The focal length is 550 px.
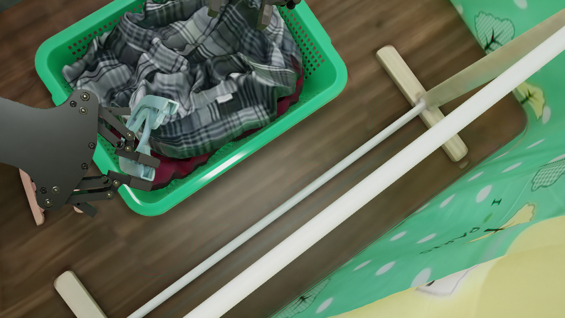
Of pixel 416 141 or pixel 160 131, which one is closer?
pixel 416 141

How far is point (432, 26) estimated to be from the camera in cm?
91.2

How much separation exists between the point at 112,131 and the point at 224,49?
0.637 ft

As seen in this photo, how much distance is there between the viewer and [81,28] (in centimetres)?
71.4

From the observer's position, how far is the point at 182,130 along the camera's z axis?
2.359 feet

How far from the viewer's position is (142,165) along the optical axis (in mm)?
426

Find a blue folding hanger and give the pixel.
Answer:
[141, 109]

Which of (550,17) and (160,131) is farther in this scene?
(160,131)

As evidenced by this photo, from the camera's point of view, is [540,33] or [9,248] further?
[9,248]

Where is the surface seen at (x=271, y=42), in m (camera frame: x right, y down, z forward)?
(-0.015, -0.165, 0.773)

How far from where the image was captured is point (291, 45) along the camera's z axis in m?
0.787

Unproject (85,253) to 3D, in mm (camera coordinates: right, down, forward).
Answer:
(-284, 136, 789)

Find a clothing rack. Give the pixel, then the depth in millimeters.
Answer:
(511, 63), 629 millimeters

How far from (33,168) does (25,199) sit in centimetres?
45.1

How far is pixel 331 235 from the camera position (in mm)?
846

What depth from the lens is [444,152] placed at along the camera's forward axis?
890mm

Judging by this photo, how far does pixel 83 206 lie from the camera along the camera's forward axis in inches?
15.88

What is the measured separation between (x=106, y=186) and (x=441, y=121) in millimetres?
252

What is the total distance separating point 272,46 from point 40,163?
0.450 meters
